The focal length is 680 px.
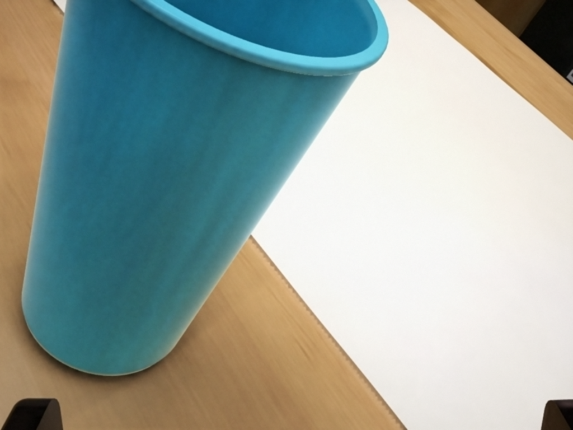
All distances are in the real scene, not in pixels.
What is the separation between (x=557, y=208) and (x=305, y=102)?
0.334 metres

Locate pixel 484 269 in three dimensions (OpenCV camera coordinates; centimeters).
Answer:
(10.2, 2.8, 35.3)

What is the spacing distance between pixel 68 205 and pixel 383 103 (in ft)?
0.976

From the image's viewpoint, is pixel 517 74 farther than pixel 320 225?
Yes

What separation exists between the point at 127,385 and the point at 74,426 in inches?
0.88

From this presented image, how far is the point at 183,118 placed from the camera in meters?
0.143

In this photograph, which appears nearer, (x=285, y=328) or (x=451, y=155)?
(x=285, y=328)

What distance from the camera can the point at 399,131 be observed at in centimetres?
42.0

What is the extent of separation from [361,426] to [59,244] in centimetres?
13.2

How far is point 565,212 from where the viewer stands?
435mm

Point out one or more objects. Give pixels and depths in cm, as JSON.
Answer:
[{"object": "light blue cup", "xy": [168, 110], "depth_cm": 14.3}]

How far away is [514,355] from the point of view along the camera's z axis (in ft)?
1.028

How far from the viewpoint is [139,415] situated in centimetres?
21.8

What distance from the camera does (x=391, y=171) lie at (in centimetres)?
38.3

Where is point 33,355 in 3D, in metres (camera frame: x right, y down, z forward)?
(-0.081, 0.045, 0.218)

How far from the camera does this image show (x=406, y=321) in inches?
11.79

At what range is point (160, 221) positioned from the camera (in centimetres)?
16.6

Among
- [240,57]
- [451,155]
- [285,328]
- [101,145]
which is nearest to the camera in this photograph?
[240,57]
